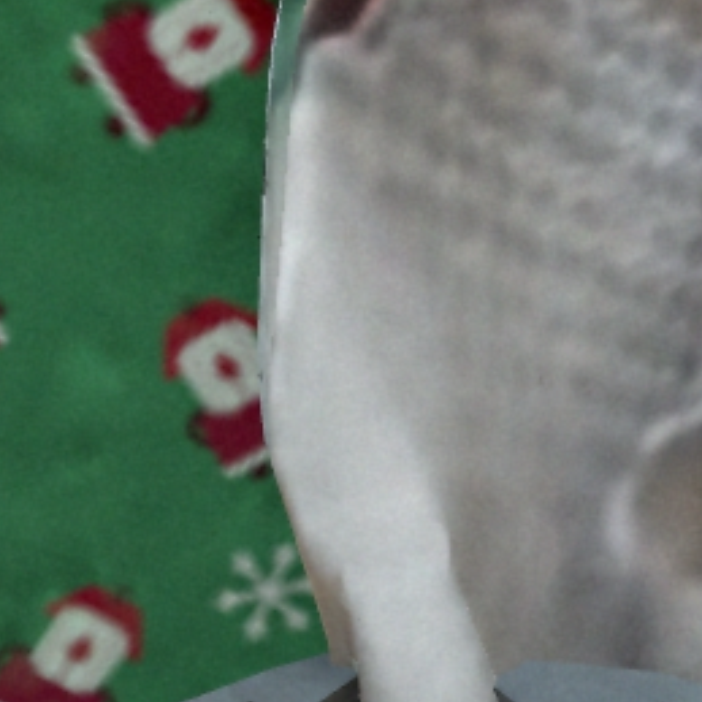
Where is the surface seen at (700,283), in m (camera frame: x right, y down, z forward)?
(0.037, -0.007, 0.166)

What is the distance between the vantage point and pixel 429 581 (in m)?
0.110

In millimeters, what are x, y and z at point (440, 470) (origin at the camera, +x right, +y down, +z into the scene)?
(7, 9, 119)

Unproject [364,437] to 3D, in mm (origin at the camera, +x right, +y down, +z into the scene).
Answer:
(1, 6, 116)

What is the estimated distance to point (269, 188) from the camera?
12.4 cm

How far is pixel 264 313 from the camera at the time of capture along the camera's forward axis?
12.2 centimetres

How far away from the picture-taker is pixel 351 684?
0.364 ft

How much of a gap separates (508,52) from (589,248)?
2.2cm

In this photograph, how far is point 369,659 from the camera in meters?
0.108

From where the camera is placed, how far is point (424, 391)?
0.123m

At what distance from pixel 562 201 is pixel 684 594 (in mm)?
48

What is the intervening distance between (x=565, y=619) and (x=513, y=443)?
22 millimetres

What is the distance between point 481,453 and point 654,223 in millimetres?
42

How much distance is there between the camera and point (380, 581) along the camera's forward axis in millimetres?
111

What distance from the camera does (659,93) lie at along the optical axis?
0.159m

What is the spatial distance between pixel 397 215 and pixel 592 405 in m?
0.038

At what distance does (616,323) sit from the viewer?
0.525ft
